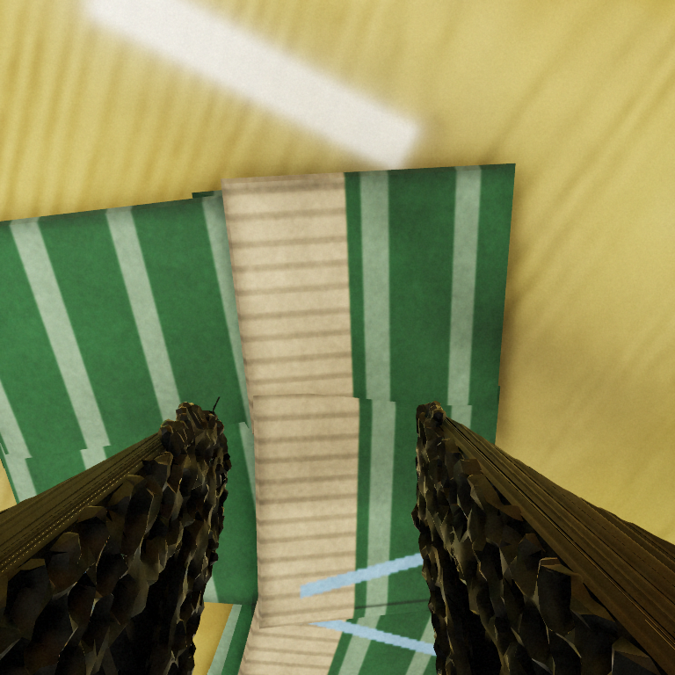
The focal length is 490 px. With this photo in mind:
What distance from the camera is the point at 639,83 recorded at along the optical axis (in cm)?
13.5

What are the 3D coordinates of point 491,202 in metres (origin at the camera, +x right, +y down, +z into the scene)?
(0.043, -0.037, 0.137)

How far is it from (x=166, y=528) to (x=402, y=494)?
119 mm

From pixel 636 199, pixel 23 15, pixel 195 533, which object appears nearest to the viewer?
pixel 195 533

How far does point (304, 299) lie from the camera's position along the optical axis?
0.141 m

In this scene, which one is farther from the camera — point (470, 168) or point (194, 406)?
point (470, 168)

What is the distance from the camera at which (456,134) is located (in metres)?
0.138

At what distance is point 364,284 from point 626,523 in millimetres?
107

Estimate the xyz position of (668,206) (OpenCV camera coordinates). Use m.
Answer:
(0.099, -0.039, 0.148)

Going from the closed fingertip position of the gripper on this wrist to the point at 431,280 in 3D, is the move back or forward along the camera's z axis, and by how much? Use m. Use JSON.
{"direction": "forward", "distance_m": 0.062}

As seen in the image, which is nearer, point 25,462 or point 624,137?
point 624,137

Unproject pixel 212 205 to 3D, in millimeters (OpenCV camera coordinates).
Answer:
(-34, -36, 134)

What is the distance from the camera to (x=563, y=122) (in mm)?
138

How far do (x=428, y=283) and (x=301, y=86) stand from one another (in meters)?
0.064

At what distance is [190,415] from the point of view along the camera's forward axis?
6.7 centimetres

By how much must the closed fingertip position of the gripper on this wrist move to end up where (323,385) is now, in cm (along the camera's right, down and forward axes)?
(-0.1, -0.3, 7.0)

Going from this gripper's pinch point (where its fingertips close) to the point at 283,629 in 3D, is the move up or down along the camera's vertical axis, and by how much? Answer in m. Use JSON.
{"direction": "down", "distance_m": 0.086}

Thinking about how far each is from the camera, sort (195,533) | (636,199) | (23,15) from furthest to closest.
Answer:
(636,199) > (23,15) > (195,533)

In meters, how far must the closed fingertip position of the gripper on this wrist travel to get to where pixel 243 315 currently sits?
0.069

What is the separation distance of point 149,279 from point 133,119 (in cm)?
4.3

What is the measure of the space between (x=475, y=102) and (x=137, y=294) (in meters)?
0.108

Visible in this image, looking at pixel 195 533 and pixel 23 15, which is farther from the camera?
pixel 23 15

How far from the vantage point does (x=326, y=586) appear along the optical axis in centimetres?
16.7

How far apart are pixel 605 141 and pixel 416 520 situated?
123 mm

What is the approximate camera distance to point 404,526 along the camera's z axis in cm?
16.6

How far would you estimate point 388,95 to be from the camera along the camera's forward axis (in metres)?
0.134

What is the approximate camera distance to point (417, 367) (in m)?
0.153
